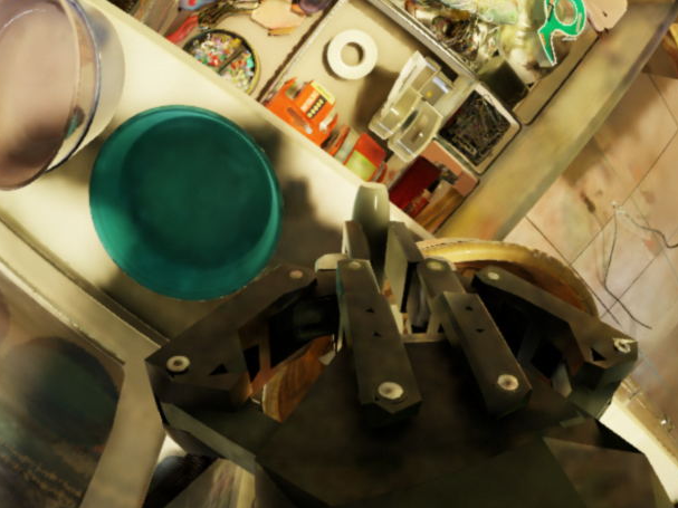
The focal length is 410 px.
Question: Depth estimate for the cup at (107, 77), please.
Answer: 0.179 metres

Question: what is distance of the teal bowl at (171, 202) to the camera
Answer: 0.247 metres

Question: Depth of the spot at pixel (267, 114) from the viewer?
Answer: 0.249 metres

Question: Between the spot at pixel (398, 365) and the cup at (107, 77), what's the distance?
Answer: 0.201 metres

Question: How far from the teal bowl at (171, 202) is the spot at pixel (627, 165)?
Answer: 1.527 metres

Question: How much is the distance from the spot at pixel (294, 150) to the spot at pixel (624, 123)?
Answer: 1.420 metres

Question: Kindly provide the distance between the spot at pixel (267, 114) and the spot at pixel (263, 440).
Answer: 0.216 metres

